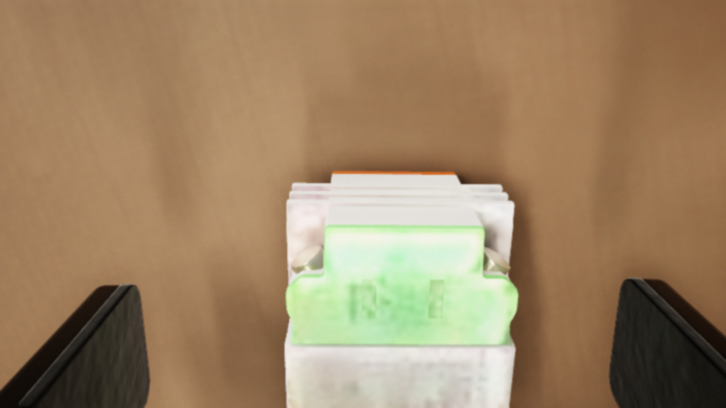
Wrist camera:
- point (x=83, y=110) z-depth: 11.5 centimetres
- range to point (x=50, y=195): 12.0 centimetres
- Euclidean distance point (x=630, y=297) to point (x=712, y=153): 4.2 centimetres
